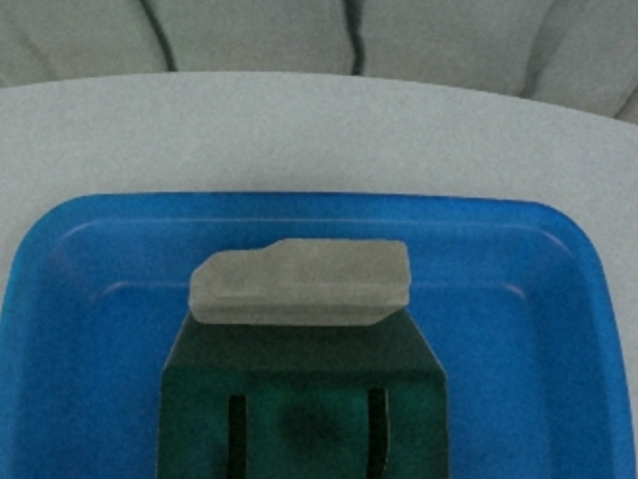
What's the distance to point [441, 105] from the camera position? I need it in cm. Point [441, 105] sits about 24.5cm away.
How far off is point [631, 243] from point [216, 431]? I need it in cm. 25.1cm
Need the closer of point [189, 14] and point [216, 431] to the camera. point [216, 431]
